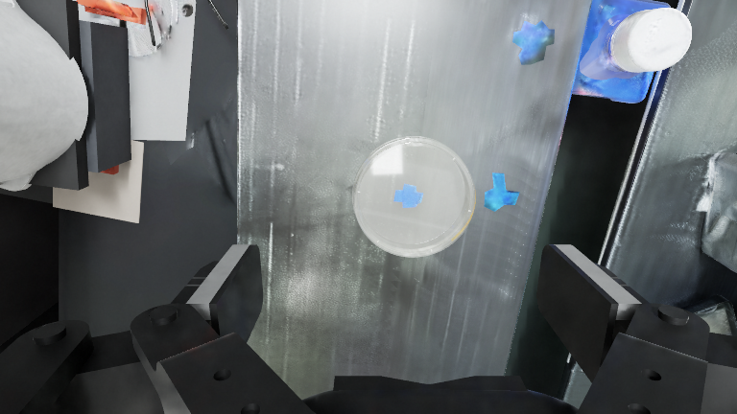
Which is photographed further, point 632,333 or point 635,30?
point 635,30

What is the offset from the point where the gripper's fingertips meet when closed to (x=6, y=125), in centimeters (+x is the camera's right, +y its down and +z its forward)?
(-28.4, -8.1, 18.7)

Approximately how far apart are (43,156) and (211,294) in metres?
0.394

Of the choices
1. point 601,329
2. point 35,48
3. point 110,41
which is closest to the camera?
point 601,329

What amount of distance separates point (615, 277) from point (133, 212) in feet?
1.716

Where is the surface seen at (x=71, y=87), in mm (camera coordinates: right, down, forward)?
(-261, -105, 376)

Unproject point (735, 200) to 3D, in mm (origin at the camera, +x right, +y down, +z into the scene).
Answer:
(280, -5, 326)

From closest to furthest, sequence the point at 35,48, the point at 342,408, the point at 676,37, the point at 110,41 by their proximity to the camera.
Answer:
the point at 342,408 < the point at 676,37 < the point at 35,48 < the point at 110,41

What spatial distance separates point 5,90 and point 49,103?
0.128 feet

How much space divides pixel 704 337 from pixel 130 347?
0.109 metres

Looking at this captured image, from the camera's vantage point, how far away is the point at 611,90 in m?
0.332

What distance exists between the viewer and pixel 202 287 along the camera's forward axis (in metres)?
0.099

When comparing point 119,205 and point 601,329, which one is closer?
point 601,329

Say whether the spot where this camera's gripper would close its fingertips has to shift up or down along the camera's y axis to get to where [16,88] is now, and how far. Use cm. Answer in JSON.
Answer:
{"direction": "up", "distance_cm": 10.9}

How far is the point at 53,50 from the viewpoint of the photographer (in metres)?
0.367

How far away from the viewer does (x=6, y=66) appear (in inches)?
12.70

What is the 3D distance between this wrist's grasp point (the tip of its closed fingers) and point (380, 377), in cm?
6.7

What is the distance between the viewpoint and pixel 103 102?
418 millimetres

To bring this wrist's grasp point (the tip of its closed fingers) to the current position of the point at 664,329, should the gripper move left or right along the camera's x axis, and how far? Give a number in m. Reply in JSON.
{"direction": "right", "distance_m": 0.046}

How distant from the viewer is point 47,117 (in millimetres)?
359

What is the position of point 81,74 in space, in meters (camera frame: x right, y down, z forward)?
(-0.258, -0.119, 0.385)

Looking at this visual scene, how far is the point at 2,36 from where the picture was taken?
1.085 ft

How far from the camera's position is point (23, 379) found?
68 mm

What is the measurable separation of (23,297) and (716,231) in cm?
95.4

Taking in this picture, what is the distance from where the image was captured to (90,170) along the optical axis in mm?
425

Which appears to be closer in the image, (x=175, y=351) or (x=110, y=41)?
(x=175, y=351)
